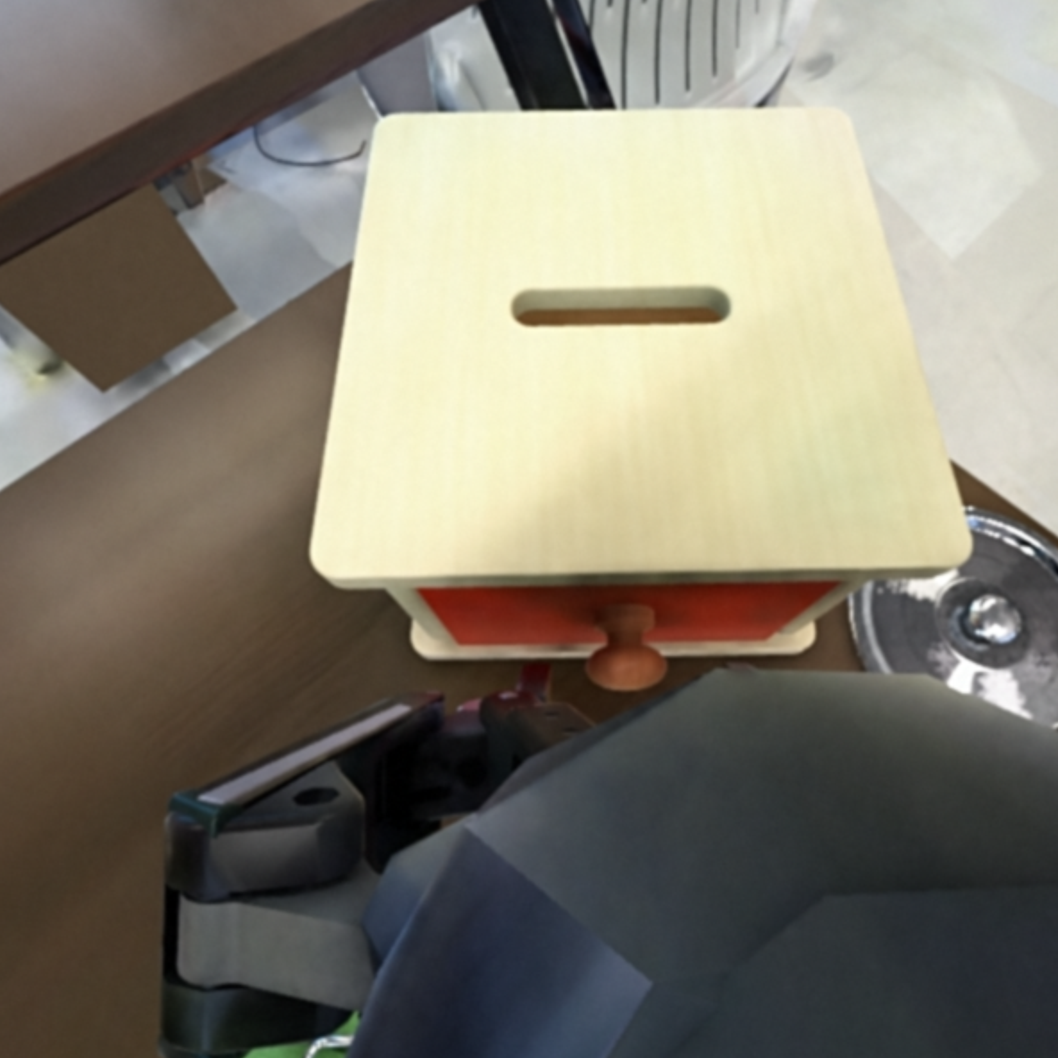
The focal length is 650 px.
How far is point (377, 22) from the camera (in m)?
0.203
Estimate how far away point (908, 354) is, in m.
0.164
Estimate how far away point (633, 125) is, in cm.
19.9
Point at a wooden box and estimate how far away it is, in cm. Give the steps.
Position in the image: (619, 340)
Edge pixels: (332, 404), (931, 395)
Size in pixels = √((931 - 332)² + (404 - 395)²) = 599 px
True size ≈ 14.7 cm
Distance = focal length × true size / size in pixels = 650 × 14.7 / 599 = 16.0 cm
